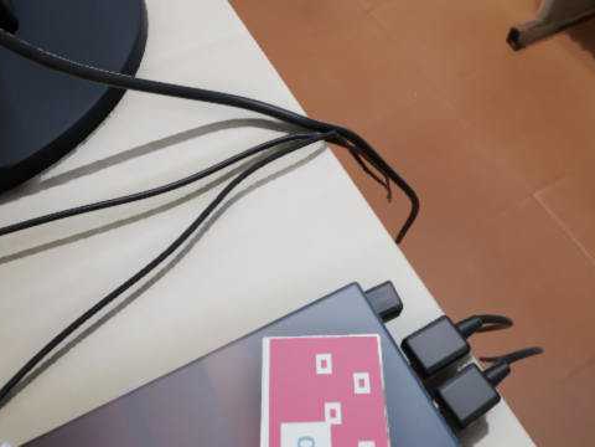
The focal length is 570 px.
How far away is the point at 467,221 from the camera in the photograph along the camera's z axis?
1.086 m

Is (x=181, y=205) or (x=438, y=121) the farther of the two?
(x=438, y=121)

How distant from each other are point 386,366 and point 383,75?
3.948 ft

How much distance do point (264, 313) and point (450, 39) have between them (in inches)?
50.73

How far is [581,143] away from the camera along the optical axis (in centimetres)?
117.3

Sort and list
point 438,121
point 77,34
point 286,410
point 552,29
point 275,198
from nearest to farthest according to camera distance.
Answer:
point 286,410, point 275,198, point 77,34, point 438,121, point 552,29

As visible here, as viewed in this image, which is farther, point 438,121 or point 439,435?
point 438,121

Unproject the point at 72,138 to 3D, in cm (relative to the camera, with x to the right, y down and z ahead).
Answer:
(-10.0, -3.8, 25.7)

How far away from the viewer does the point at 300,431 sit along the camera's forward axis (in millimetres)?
141

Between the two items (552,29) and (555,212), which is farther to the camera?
(552,29)

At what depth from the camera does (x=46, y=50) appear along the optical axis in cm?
27.3

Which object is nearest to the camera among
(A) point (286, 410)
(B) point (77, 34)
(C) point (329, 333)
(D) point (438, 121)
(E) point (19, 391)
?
(A) point (286, 410)

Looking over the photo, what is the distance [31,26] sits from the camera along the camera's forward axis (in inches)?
11.03

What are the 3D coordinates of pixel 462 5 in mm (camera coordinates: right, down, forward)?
(419, -551, 1410)

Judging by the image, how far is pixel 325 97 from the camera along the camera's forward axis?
126.7 centimetres

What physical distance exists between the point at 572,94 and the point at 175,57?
3.902 feet

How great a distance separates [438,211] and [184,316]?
0.941 m

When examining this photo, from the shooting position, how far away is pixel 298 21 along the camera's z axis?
4.592ft

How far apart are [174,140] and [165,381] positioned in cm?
12.7

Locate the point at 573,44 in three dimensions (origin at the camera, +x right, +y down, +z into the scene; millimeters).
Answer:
(663, -431, 1326)

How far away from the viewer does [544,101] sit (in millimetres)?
1237

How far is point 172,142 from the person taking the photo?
26.2cm

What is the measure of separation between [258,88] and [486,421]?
0.589ft
